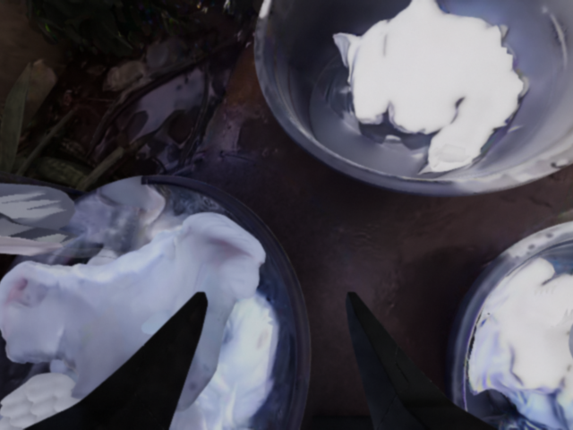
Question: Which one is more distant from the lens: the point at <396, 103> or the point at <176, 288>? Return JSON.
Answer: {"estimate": "point at <396, 103>"}

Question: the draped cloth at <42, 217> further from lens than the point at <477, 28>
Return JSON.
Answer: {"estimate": false}

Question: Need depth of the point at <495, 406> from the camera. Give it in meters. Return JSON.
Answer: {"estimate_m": 0.396}

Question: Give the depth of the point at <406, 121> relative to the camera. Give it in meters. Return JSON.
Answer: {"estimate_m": 0.464}

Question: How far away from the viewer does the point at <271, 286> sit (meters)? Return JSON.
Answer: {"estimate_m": 0.328}

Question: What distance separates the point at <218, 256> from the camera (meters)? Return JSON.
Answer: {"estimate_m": 0.301}

